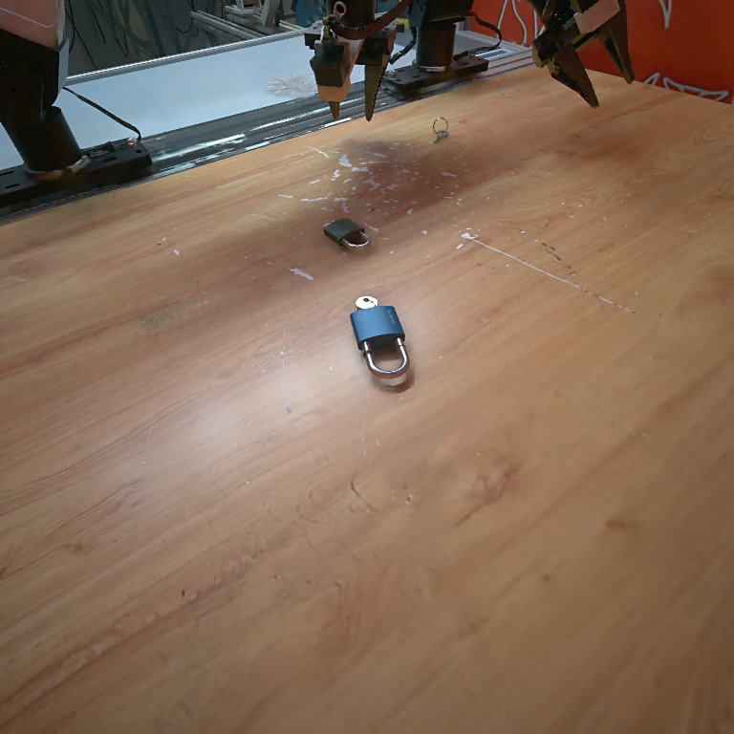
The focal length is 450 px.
which one is more distant the black padlock at column 340, row 227 or the blue padlock at column 383, row 319

black padlock

Give the 3D distance separating the spot at pixel column 174, row 421 and the black padlock at column 340, row 227. Answer in mm. Just the number.

250

Camera distance of the spot at pixel column 174, row 421 (mm)? Just the number.

315

please estimate depth for the spot at pixel column 226, row 642
Answer in mm. Just the number.

222

Which object lies further away from the lens, the spot at pixel column 371, row 190 or the spot at pixel column 115, row 718?

spot at pixel column 371, row 190

